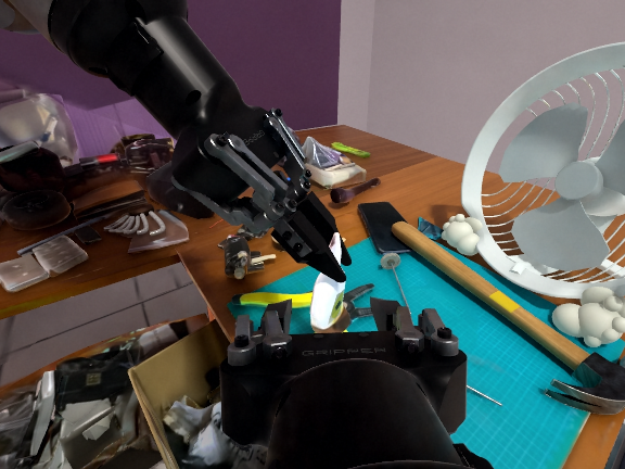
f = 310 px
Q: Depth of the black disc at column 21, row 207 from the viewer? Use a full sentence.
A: The distance from the camera to the black disc at column 21, row 207 is 20.0 inches.
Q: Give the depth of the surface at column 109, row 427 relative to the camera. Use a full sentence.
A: The surface at column 109, row 427 is at a depth of 22.3 inches.
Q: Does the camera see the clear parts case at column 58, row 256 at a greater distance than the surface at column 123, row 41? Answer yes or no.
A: Yes.
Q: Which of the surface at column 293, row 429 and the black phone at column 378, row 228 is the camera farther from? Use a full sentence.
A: In terms of distance to the camera, between the surface at column 293, row 429 and the black phone at column 378, row 228 the larger belongs to the black phone at column 378, row 228.
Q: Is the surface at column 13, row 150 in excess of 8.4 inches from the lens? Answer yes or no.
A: Yes.
